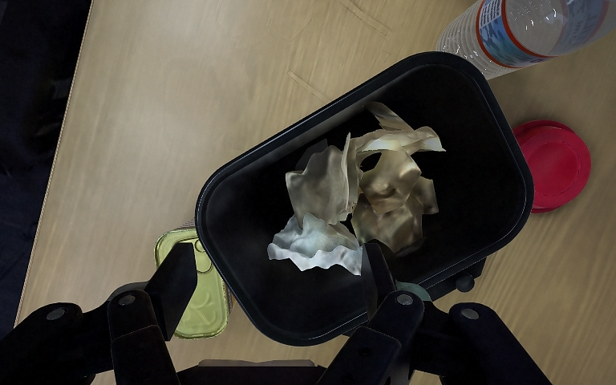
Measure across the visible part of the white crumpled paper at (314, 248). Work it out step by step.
True size ~ 3.4 cm
Endpoints: (313, 267), (317, 218)
Size in the image = sqrt((317 - 313)**2 + (267 - 218)**2) = 49 px
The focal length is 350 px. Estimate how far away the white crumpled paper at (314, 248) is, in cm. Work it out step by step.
Distance = focal length * true size / size in the image = 350 * 3.4 / 49 = 24.3 cm
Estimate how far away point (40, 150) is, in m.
1.192
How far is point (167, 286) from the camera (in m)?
0.124
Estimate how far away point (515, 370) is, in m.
0.084
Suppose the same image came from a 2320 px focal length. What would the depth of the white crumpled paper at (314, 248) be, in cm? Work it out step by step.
Distance = focal length * true size / size in the image = 2320 * 3.4 / 49 = 161.0 cm
